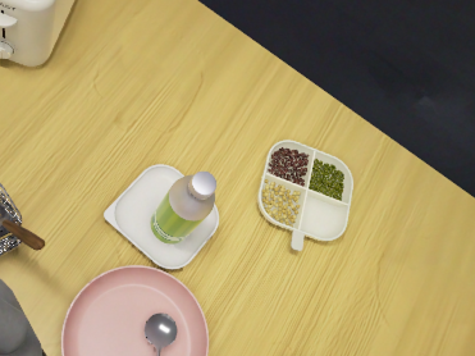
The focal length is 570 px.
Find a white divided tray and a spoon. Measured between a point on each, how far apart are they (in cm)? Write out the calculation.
White divided tray: at (324, 220), depth ≈ 93.1 cm
Spoon: at (154, 329), depth ≈ 79.3 cm
Gap in the image plane ≈ 30.7 cm
Depth gap = 93.1 - 79.3 = 13.8 cm
Total distance = √(gap in the image plane² + depth gap²) = √(30.7² + 13.8²) = 33.7 cm
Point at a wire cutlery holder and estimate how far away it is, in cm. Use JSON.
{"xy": [5, 249], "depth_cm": 77.8}
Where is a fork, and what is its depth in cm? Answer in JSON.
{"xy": [33, 238], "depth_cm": 63.0}
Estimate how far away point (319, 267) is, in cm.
90.2
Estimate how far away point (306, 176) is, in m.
0.94
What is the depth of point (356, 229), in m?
0.94
